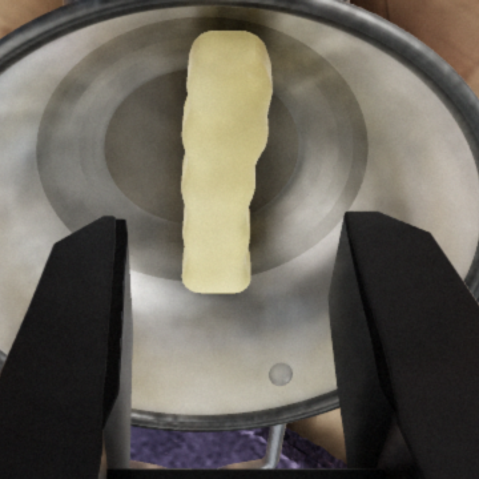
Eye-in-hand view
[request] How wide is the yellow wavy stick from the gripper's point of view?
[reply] 0.012 m
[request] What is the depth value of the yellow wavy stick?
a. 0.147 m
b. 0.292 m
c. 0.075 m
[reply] a
